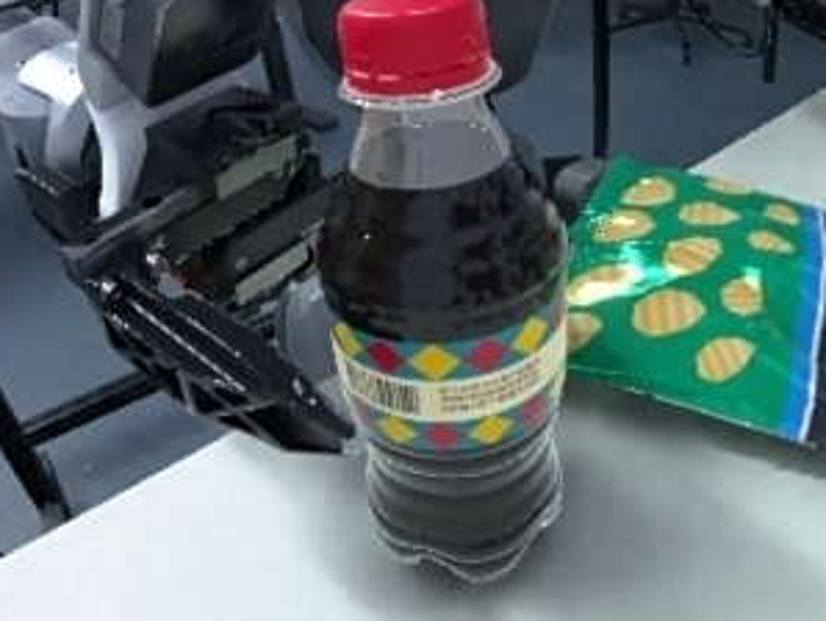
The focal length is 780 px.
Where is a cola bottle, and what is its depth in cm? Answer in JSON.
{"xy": [408, 317], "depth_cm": 15.3}
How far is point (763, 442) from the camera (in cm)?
23.0
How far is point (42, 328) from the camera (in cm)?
184.5
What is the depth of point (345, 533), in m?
0.24
